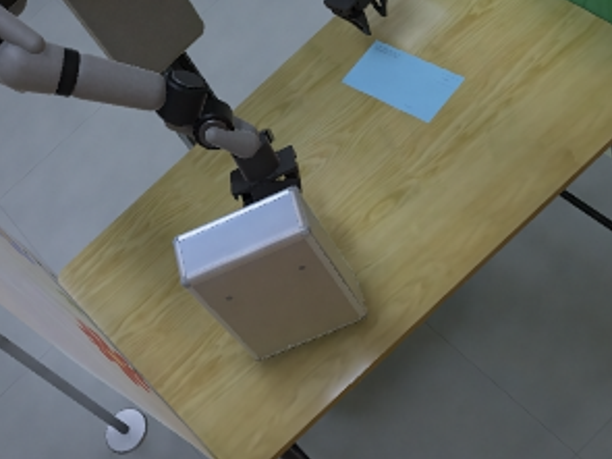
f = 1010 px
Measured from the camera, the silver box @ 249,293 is 1.44 m away.
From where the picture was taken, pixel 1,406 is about 2.69 m away.
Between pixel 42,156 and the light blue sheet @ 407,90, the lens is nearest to the light blue sheet @ 407,90.
